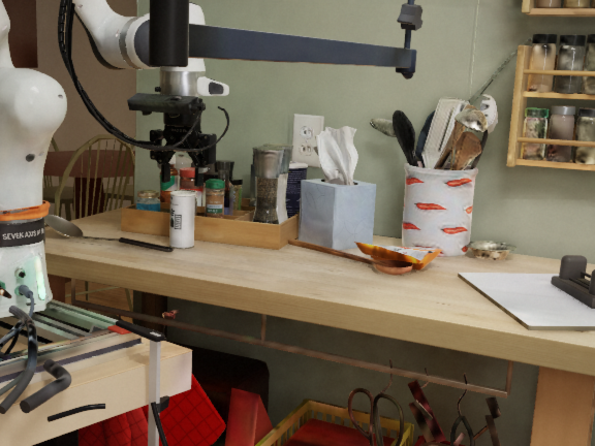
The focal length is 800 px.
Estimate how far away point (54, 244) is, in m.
1.591
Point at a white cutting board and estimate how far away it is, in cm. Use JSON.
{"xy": [519, 292], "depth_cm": 132.6}
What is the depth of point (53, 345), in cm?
117.1
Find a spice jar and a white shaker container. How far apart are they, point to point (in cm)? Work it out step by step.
Spice jar: at (542, 60), depth ≈ 150.0 cm
White shaker container: at (185, 227), depth ≈ 157.6 cm
Offset in the image plane ≈ 74.8 cm
Depth offset = 157.6 - 150.0 = 7.6 cm
Straight-line distance = sqrt(offset in the image plane^2 + depth offset^2) = sqrt(74.8^2 + 7.6^2) = 75.2 cm
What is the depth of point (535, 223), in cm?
162.2
